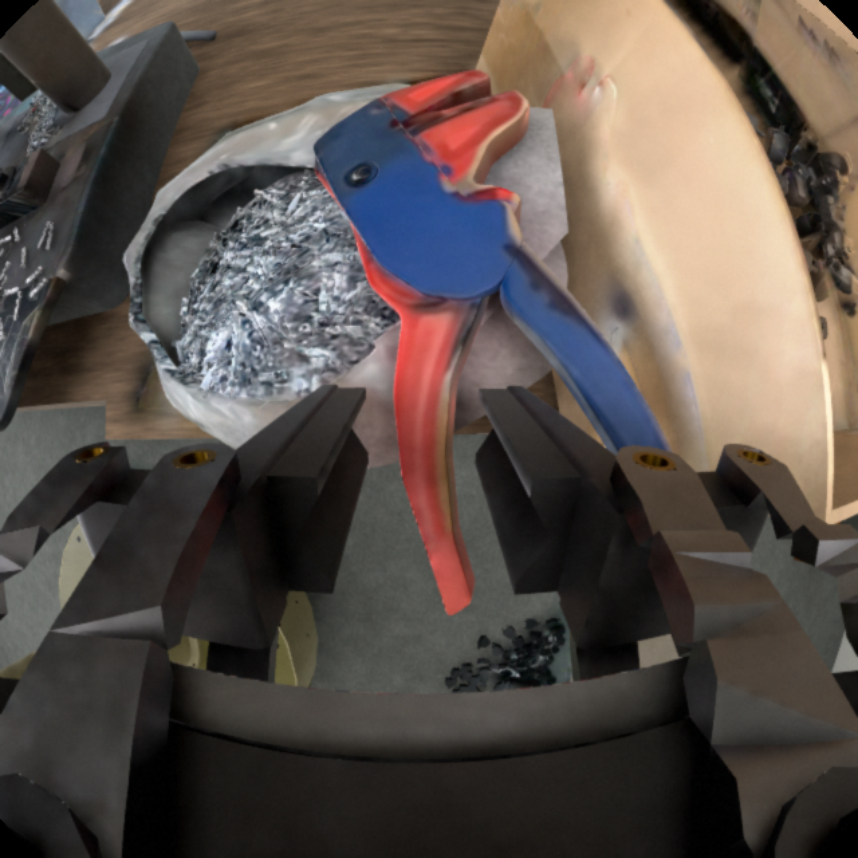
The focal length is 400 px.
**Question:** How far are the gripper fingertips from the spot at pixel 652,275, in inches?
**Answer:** 3.7 inches

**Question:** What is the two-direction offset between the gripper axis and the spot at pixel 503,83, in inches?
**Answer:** right: 1.9 inches / up: 6.6 inches

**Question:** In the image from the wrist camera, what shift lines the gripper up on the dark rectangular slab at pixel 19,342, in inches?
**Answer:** left: 8.6 inches / up: 1.4 inches

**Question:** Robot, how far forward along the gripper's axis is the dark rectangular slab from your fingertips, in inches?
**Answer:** 1.6 inches

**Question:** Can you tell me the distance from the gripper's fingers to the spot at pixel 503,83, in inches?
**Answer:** 8.4 inches

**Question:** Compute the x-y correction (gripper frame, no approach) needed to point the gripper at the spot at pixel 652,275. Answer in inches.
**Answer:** right: 3.1 inches / up: 1.8 inches

